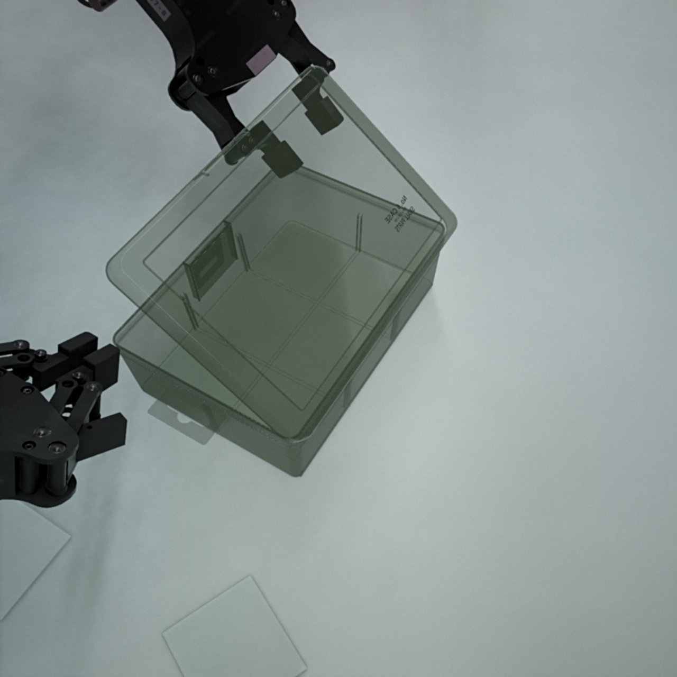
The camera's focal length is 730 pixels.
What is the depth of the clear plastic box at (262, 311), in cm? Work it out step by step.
Physical span ≈ 18.6 cm
Edges: (154, 417), (412, 166)
Span in the image = √((412 − 154)² + (417 − 166)²) = 360 px
Depth = focal length × physical span ÷ span in the image = 730 × 18.6 ÷ 360 = 37.7 cm
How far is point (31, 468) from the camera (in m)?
0.269
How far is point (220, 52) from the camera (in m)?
0.388
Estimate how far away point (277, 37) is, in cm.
41.0
